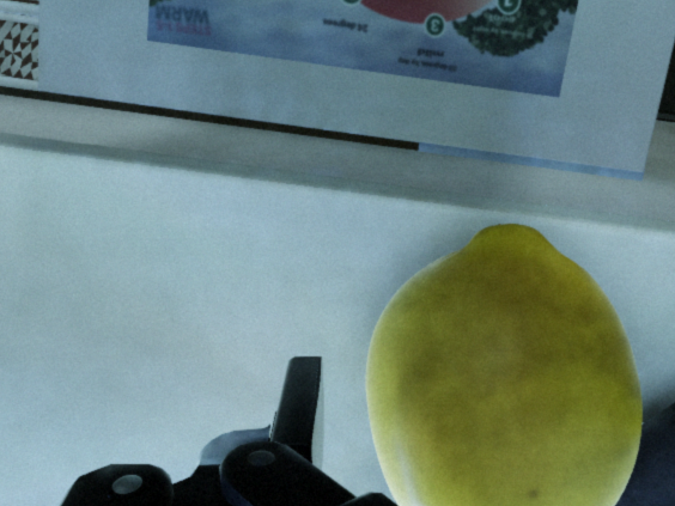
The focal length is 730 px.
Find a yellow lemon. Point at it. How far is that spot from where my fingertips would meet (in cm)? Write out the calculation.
Where the fingertips would meet: pixel (499, 371), depth ≈ 16.7 cm
Yellow lemon: pixel (498, 361), depth ≈ 14.5 cm
Forward = object depth - fingertip depth = 14.5 - 16.7 = -2.2 cm
Right of the fingertips ≈ -0.4 cm
Down from the fingertips ≈ -0.6 cm
Distance = √(forward² + right² + down²) = √((-2.2)² + (-0.4)² + (-0.6)²) = 2.3 cm
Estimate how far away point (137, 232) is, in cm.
19.7
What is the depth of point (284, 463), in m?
0.106
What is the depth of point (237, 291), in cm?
20.2
